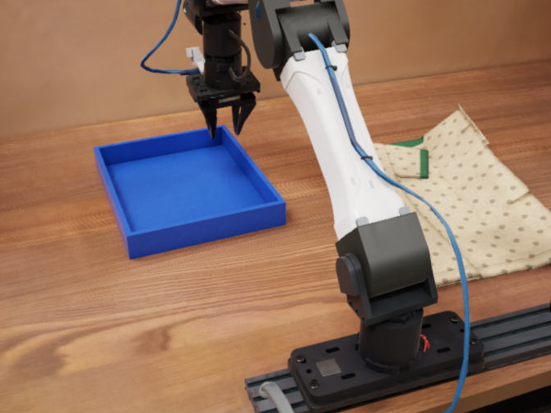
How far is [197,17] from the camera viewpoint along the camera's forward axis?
1.001 metres

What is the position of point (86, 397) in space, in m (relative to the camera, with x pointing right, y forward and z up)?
(-0.200, 0.717, -0.202)

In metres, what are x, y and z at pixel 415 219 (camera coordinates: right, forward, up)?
(0.138, 0.672, -0.012)

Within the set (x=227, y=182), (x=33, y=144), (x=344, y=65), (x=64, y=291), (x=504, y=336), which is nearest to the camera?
(x=344, y=65)

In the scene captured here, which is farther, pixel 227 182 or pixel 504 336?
pixel 227 182

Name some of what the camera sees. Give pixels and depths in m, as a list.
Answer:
- box [157,174]: 1.117 m

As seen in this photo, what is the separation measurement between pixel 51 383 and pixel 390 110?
859 mm

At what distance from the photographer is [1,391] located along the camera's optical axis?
0.724m

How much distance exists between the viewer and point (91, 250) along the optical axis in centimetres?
94.4

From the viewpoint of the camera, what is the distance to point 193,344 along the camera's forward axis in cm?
78.5

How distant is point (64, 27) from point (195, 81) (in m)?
0.316

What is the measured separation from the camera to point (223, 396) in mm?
718

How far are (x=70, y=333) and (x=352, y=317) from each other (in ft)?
1.106

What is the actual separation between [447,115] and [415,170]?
0.259 meters

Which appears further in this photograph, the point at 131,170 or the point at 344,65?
the point at 131,170

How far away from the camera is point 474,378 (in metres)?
0.740

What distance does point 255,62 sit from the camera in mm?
1338

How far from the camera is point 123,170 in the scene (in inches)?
44.48
